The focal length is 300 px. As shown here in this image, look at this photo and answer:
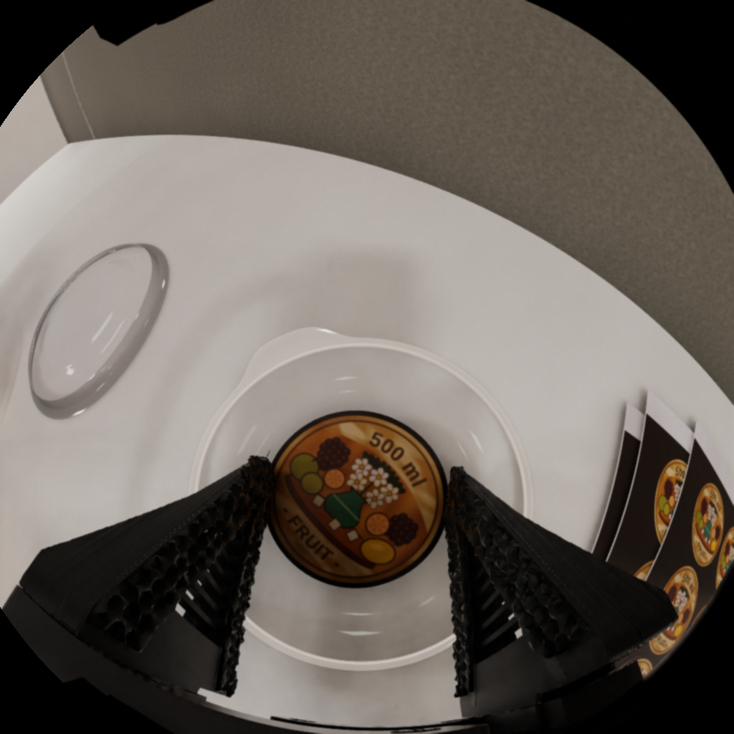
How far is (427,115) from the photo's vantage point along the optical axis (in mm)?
167

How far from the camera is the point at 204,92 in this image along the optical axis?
231mm

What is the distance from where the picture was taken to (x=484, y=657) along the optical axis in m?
0.050

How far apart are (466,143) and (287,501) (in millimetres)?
245

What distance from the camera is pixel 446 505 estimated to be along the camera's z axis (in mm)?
92

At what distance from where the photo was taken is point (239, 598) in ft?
0.206

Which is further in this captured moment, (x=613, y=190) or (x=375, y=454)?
(x=613, y=190)

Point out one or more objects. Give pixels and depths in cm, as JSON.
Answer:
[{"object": "black sticker sheets", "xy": [636, 526], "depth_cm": 9.7}, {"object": "clear lid", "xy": [74, 343], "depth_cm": 13.1}, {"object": "round sticker", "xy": [389, 502], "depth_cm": 9.5}, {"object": "black sticker sheet", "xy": [623, 482], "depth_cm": 11.1}]

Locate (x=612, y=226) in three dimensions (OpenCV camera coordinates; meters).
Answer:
(0.173, -0.099, 0.147)

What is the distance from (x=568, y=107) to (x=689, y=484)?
0.811 ft

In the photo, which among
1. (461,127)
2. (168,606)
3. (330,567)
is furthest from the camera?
(461,127)

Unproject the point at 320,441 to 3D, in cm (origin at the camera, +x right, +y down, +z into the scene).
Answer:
(-1.7, 2.6, 10.4)

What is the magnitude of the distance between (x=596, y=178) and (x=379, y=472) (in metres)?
0.220

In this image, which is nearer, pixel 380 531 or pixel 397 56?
pixel 380 531

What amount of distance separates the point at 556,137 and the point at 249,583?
27.2 cm

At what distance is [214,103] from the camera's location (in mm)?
243

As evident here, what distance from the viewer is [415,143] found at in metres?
0.193

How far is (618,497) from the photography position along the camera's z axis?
0.352 feet
